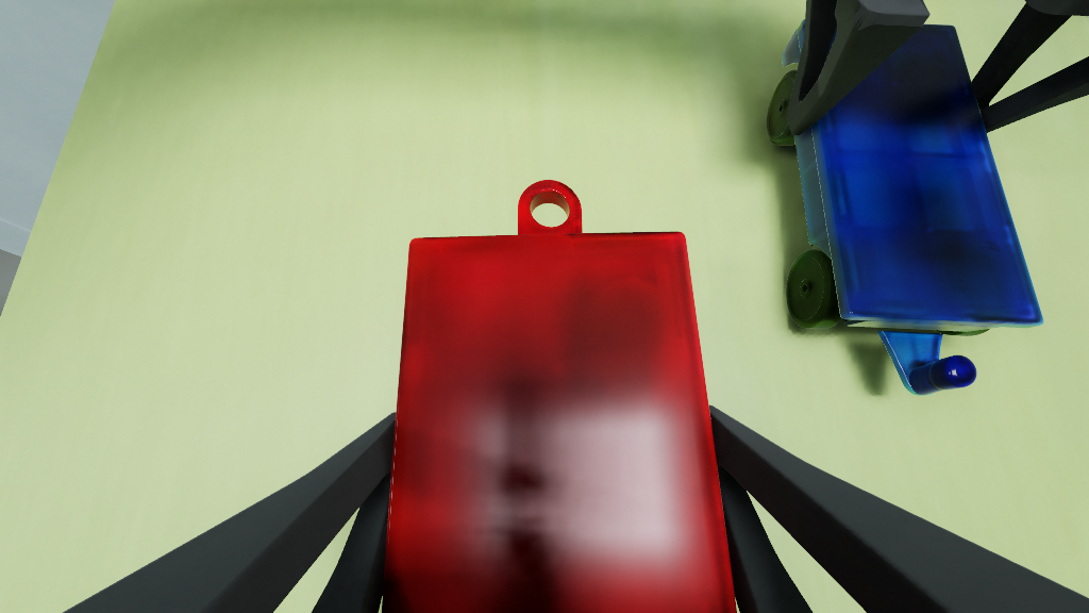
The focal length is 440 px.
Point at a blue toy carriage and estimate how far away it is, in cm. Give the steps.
Pixel: (917, 156)
Opposite edges: (811, 245), (1002, 187)
Span in pixels = sqrt((1002 - 811)^2 + (245 - 187)^2) = 200 px
Physical span ≈ 8.0 cm
Distance = focal length * physical span / span in pixels = 440 * 8.0 / 200 = 17.6 cm
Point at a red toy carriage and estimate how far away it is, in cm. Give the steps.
Pixel: (550, 490)
Opposite edges: (396, 396), (707, 396)
Span in pixels = 707 - 396 = 311 px
Physical span ≈ 7.5 cm
Distance = focal length * physical span / span in pixels = 440 * 7.5 / 311 = 10.6 cm
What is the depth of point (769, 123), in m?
0.242
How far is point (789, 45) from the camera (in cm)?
22.6
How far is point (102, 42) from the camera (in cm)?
26.0
